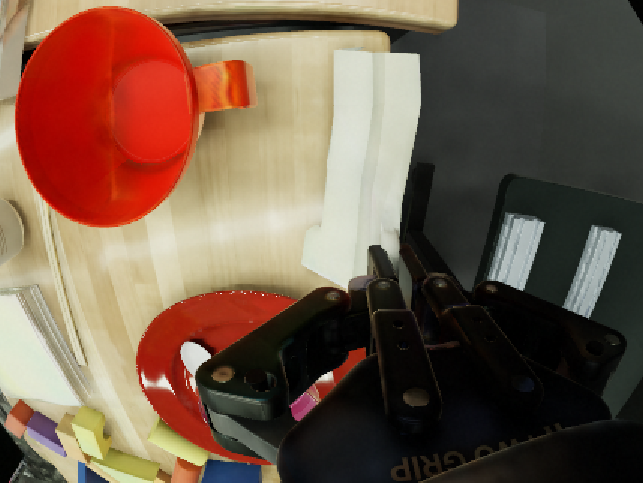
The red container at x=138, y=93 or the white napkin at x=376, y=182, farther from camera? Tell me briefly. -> That would be the red container.
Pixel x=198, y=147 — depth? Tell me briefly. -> The camera is 0.259 meters from pixel x=198, y=147.
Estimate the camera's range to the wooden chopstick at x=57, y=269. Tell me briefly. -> Around 0.292 meters.
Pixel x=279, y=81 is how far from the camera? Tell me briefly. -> About 0.242 meters.
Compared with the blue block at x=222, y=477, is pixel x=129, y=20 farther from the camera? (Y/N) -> N.
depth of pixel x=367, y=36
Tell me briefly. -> About 0.229 meters.
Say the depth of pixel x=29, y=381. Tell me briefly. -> It's about 0.326 meters away.
